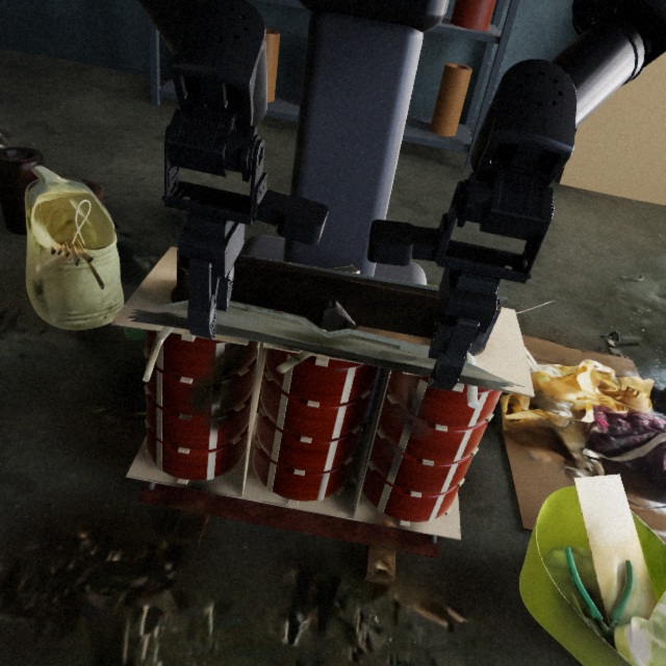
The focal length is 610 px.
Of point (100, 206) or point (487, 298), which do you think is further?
point (100, 206)

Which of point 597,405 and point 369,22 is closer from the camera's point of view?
point 369,22

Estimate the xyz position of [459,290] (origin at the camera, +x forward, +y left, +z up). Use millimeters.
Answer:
(660, -137, 46)

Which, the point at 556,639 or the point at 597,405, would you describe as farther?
the point at 597,405

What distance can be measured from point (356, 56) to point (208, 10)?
15.60 inches

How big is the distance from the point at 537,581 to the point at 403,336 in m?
0.50

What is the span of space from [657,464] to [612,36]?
99.7cm

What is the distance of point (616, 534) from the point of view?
109.5cm

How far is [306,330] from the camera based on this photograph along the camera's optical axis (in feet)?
2.62

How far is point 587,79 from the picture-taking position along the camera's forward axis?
0.65 meters

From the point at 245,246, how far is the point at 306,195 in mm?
466

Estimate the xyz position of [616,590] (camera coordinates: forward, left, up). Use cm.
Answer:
(104.8, -49.0, -44.5)

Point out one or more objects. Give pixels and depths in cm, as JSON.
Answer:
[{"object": "cream container", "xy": [81, 278], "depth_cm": 144.2}, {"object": "cream strip", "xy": [610, 544], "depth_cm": 108.4}, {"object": "teal green prongs", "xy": [615, 615], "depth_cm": 101.2}, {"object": "grey metal strip", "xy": [302, 336], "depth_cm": 76.3}]

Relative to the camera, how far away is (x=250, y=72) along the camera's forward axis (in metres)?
0.58

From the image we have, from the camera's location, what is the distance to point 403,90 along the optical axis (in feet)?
3.17

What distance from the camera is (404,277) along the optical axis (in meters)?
1.47

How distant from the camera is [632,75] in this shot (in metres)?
0.69

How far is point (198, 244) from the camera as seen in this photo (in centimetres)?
65.8
